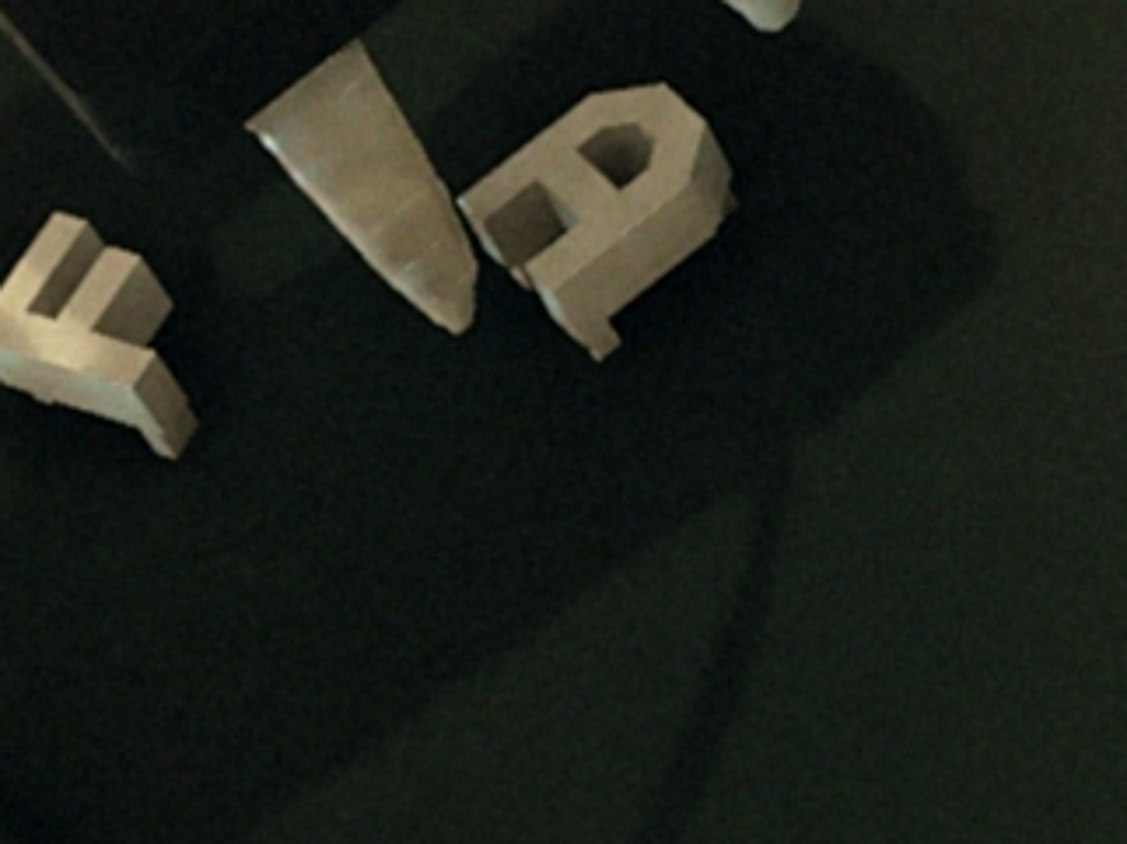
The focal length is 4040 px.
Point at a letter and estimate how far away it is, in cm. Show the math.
Location: (579, 152)
Endpoints: (542, 133), (675, 265)
Apparent size = √((675 - 542)² + (265 - 133)²) = 187 px
Actual size ≈ 2.5 cm
Distance from the camera = focal length · actual size / apparent size = 4040 · 2.5 / 187 = 54.0 cm
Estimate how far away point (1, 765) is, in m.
0.522
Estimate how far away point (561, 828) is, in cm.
48.0
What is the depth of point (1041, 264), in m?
0.505
